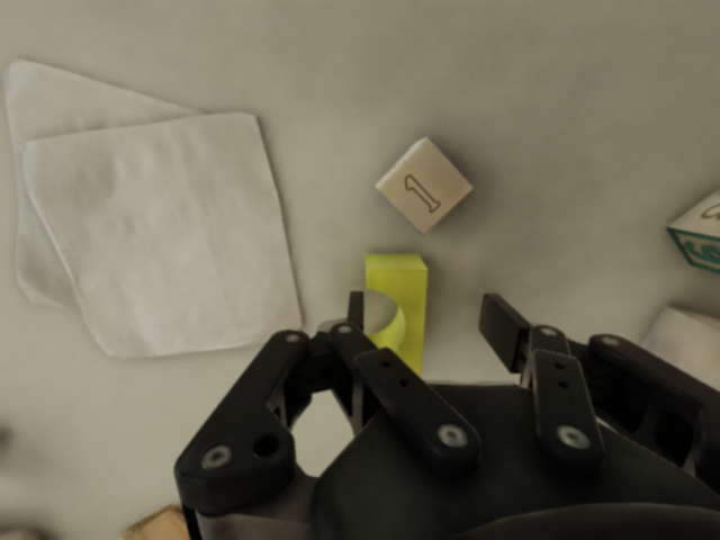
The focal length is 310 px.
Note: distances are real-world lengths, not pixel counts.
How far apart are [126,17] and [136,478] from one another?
0.943 feet

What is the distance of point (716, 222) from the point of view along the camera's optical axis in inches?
5.89

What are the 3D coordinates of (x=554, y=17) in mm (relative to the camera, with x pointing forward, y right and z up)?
(140, 87, 113)

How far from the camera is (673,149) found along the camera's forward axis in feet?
0.514

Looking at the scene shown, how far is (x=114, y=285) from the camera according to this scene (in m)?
0.175

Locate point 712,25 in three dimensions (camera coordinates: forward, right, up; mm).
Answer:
(140, 159, 110)

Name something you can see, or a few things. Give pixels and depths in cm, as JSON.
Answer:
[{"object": "cube", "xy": [416, 172], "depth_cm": 13.3}, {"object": "white napkin", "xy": [181, 221], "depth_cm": 16.4}]

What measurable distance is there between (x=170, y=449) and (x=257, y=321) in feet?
0.413

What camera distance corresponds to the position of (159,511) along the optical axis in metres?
0.237

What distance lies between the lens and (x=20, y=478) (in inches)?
9.04

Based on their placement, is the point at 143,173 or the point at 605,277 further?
the point at 605,277

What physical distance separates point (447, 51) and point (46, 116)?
7.69 inches

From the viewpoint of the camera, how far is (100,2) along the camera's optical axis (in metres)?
0.139

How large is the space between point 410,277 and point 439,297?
0.044 metres

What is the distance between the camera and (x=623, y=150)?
0.157 m

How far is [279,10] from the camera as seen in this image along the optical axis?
140 millimetres

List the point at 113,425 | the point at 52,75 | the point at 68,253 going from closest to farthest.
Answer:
the point at 52,75
the point at 68,253
the point at 113,425

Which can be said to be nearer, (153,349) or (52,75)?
(52,75)
